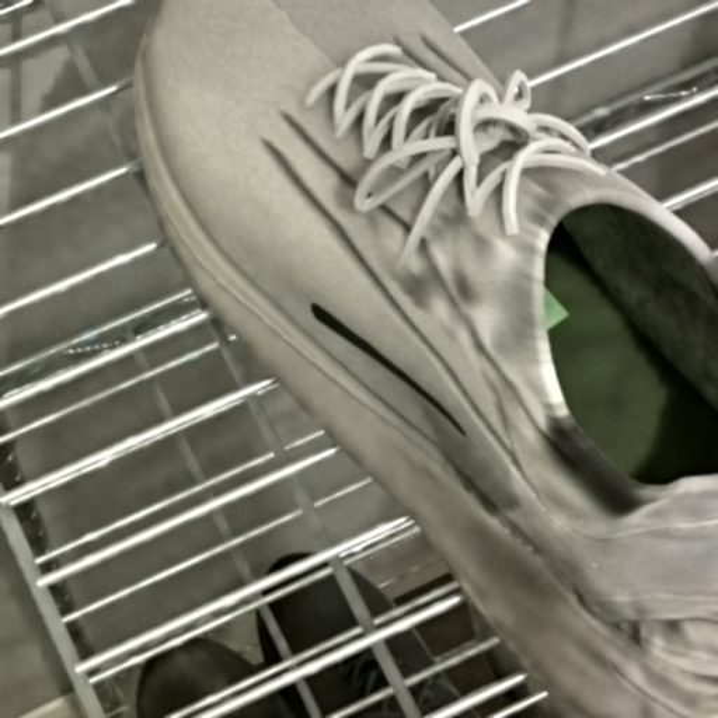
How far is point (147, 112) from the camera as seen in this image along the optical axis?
72.6cm

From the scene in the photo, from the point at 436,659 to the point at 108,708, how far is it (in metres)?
0.21

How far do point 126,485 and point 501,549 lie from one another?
2.032 feet

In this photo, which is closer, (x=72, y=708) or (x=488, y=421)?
(x=488, y=421)

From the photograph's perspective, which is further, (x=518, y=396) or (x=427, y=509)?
(x=427, y=509)

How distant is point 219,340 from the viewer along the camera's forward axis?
730 millimetres

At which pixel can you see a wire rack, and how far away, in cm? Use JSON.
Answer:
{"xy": [31, 542], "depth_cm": 115.9}

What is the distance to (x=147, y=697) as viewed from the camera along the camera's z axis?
140.1 cm

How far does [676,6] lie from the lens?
1.07 meters

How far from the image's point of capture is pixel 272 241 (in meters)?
0.68

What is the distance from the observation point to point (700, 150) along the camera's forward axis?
122.8cm

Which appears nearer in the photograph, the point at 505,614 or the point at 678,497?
the point at 678,497

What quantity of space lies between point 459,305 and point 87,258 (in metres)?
0.42

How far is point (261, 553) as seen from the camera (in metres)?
1.44

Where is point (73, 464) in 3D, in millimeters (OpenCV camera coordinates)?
(-88, 33, 708)

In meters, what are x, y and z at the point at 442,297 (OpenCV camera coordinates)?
(0.023, -0.017, 0.632)

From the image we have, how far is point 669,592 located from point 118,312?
51.0cm

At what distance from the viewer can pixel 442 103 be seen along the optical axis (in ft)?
2.16
